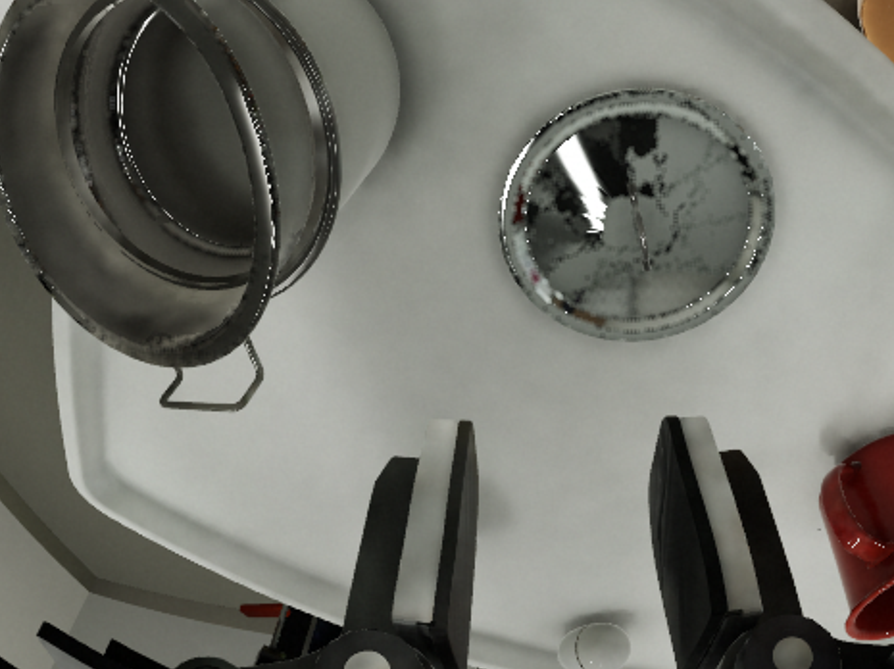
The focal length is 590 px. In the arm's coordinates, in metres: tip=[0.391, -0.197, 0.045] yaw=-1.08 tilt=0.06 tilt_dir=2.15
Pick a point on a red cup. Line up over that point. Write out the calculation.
Red cup: pixel (883, 510)
Where the gripper would land: (564, 177)
Error right in the image ≈ 0.157 m
Error up in the image ≈ -0.139 m
Image right, in the arm's axes = (cos(yaw), sin(yaw)) = (cos(-1.08), sin(-1.08)) = (0.471, -0.882)
Image up, in the arm's axes = (-sin(yaw), cos(yaw)) = (0.882, 0.471)
Move = error right × image right + error up × image up = 0.157 × (0.471, -0.882) + (-0.139) × (0.882, 0.471) = (-0.049, -0.204) m
Target = tip + move = (0.391, -0.197) + (-0.049, -0.204) = (0.342, -0.401) m
Length of the move = √((-0.049)² + (-0.204)²) = 0.210 m
Lined up before the move (within 0.02 m)? 0.210 ≥ 0.02, so no
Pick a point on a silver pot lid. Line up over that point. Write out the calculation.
Silver pot lid: pixel (627, 245)
Where the gripper would land: (564, 177)
Error right in the image ≈ 0.023 m
Error up in the image ≈ -0.025 m
Image right, in the arm's axes = (cos(yaw), sin(yaw)) = (cos(-1.08), sin(-1.08)) = (0.471, -0.882)
Image up, in the arm's axes = (-sin(yaw), cos(yaw)) = (0.882, 0.471)
Move = error right × image right + error up × image up = 0.023 × (0.471, -0.882) + (-0.025) × (0.882, 0.471) = (-0.011, -0.032) m
Target = tip + move = (0.391, -0.197) + (-0.011, -0.032) = (0.380, -0.229) m
Length of the move = √((-0.011)² + (-0.032)²) = 0.034 m
Lined up before the move (within 0.02 m)? 0.034 ≥ 0.02, so no
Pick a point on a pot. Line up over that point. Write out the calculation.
Pot: pixel (360, 120)
Where the gripper would land: (564, 177)
Error right in the image ≈ -0.055 m
Error up in the image ≈ 0.033 m
Image right, in the arm's axes = (cos(yaw), sin(yaw)) = (cos(-1.08), sin(-1.08)) = (0.471, -0.882)
Image up, in the arm's axes = (-sin(yaw), cos(yaw)) = (0.882, 0.471)
Move = error right × image right + error up × image up = -0.055 × (0.471, -0.882) + 0.033 × (0.882, 0.471) = (0.003, 0.064) m
Target = tip + move = (0.391, -0.197) + (0.003, 0.064) = (0.394, -0.133) m
Length of the move = √(0.003² + 0.064²) = 0.064 m
Lined up before the move (within 0.02 m)? 0.064 ≥ 0.02, so no
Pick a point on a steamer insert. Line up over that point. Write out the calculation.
Steamer insert: pixel (149, 75)
Where the gripper would land: (564, 177)
Error right in the image ≈ -0.119 m
Error up in the image ≈ 0.051 m
Image right, in the arm's axes = (cos(yaw), sin(yaw)) = (cos(-1.08), sin(-1.08)) = (0.471, -0.882)
Image up, in the arm's axes = (-sin(yaw), cos(yaw)) = (0.882, 0.471)
Move = error right × image right + error up × image up = -0.119 × (0.471, -0.882) + 0.051 × (0.882, 0.471) = (-0.011, 0.129) m
Target = tip + move = (0.391, -0.197) + (-0.011, 0.129) = (0.380, -0.068) m
Length of the move = √((-0.011)² + 0.129²) = 0.129 m
Lined up before the move (within 0.02 m)? 0.129 ≥ 0.02, so no
